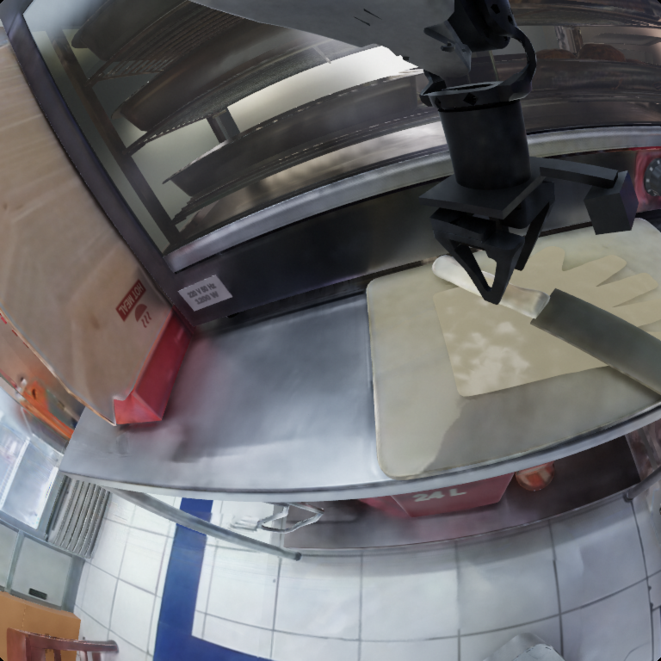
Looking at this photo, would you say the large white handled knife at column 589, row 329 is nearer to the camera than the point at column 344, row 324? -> Yes.
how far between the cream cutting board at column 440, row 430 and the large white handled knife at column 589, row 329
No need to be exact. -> 15 cm.
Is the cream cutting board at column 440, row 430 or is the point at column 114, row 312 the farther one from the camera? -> The point at column 114, row 312.
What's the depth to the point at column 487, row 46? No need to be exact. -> 11 cm.
